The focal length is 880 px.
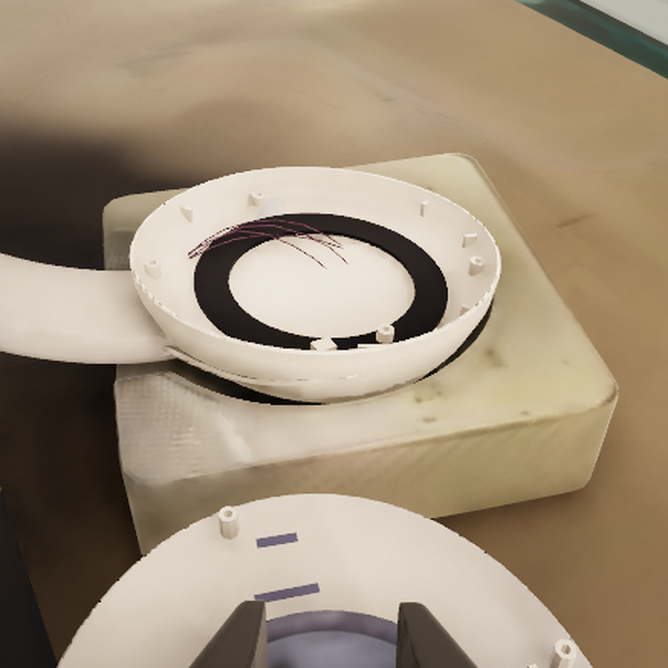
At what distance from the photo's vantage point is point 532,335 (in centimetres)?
21.6

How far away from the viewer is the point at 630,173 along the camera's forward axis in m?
0.326

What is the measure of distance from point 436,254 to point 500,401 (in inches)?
2.18

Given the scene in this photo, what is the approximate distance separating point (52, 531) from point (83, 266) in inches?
3.96

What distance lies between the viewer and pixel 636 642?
196 millimetres

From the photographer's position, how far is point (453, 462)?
7.94 inches

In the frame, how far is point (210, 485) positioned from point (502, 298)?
89 mm

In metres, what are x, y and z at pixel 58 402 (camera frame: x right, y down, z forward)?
(-0.076, 0.019, 0.242)

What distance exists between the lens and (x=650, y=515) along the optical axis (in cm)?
22.0

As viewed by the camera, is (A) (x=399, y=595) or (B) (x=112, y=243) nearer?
(A) (x=399, y=595)

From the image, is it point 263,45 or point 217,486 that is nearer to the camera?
point 217,486

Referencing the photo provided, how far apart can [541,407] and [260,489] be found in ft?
0.214

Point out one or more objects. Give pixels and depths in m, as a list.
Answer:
- white headphones (344, 323): 0.218 m

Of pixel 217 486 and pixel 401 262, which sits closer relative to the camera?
pixel 217 486

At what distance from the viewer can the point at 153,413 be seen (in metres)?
0.197

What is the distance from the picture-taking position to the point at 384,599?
0.127 metres

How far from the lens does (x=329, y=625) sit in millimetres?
122

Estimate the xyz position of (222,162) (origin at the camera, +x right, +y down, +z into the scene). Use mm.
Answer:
(-42, -64, 329)
